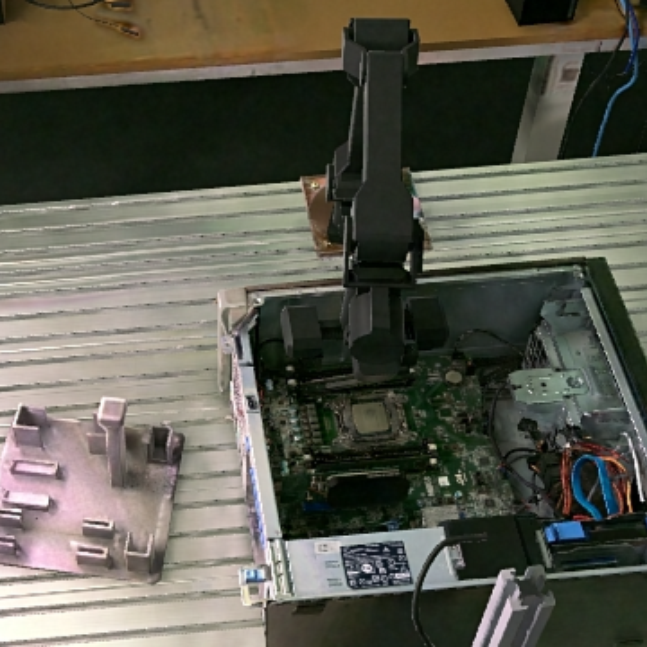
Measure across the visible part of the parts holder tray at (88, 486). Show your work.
Actual size ≈ 20.3 cm
Edge pixels: (68, 573), (95, 411)
Size in the image = √((95 − 68)² + (573 − 411)²) = 164 px
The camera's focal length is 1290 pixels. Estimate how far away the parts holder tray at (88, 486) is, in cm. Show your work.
Distance = focal length × actual size ÷ size in the image = 1290 × 20.3 ÷ 164 = 159.7 cm
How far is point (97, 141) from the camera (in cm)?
315.0
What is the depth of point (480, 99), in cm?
319.8
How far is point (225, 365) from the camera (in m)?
1.579
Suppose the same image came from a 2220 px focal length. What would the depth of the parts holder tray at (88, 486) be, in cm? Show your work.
Distance = focal length × actual size ÷ size in the image = 2220 × 20.3 ÷ 164 = 274.8 cm
